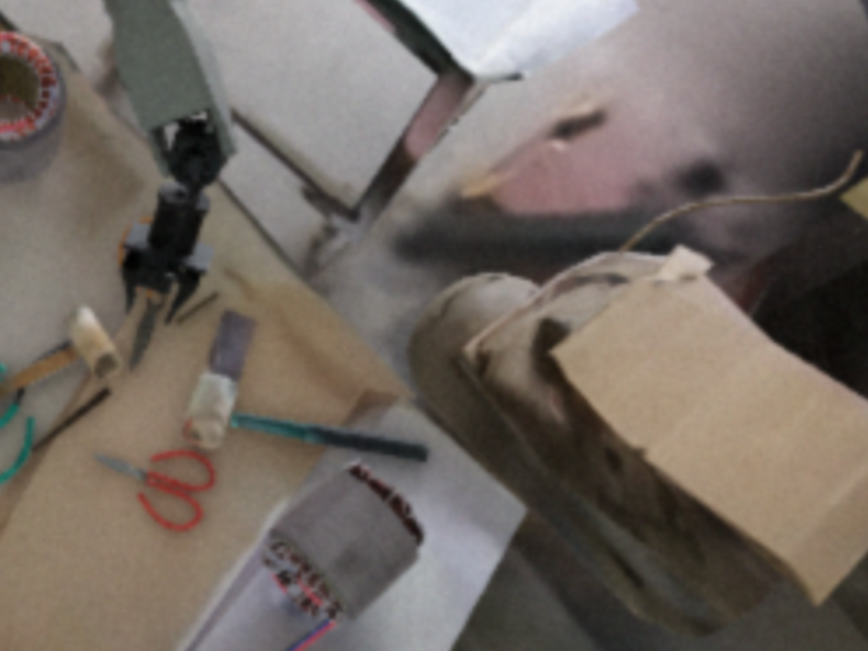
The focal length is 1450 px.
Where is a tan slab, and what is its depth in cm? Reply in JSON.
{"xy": [719, 432], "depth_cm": 199.4}
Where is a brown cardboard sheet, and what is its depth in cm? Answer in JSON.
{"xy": [68, 586], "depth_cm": 171.3}
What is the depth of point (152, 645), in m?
1.714
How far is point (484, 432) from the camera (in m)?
2.325
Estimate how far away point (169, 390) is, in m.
1.774
